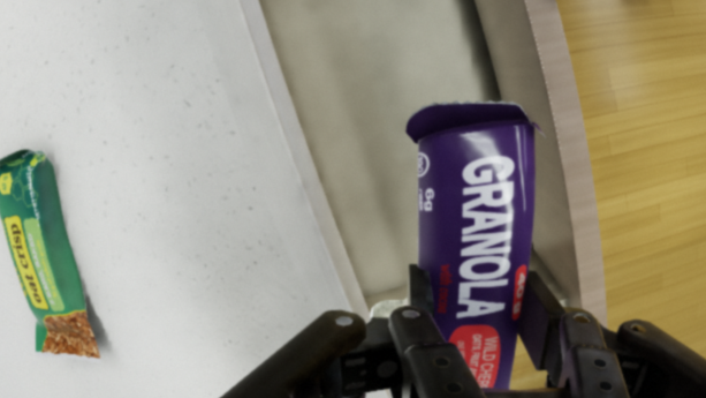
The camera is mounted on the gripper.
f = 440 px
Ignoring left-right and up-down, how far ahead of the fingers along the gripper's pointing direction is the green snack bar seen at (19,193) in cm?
1.8
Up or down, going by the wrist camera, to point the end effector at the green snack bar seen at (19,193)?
up
